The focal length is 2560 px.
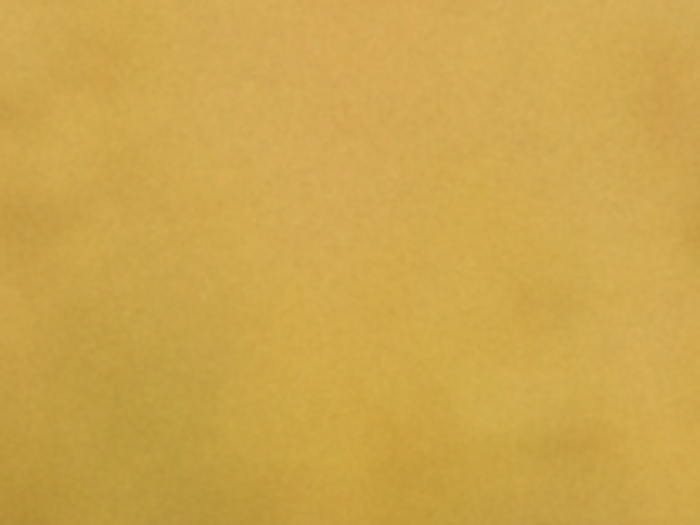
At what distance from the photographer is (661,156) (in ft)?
0.17

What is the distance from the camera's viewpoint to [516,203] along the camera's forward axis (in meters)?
0.05

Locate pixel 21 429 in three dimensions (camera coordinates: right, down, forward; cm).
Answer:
(-0.7, 0.3, 5.4)

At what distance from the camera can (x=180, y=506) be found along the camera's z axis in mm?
53

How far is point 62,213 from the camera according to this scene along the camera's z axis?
0.05 m

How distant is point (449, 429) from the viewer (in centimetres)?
5.3

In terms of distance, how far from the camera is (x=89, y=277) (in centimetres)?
5.4

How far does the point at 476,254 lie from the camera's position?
5.3 cm

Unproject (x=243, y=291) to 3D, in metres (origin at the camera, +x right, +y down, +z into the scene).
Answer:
(-0.002, 0.001, 0.054)

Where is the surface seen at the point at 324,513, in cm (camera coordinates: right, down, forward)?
(-0.1, 0.5, 5.3)

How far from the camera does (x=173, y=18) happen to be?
2.13 inches

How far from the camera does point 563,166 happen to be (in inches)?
2.10
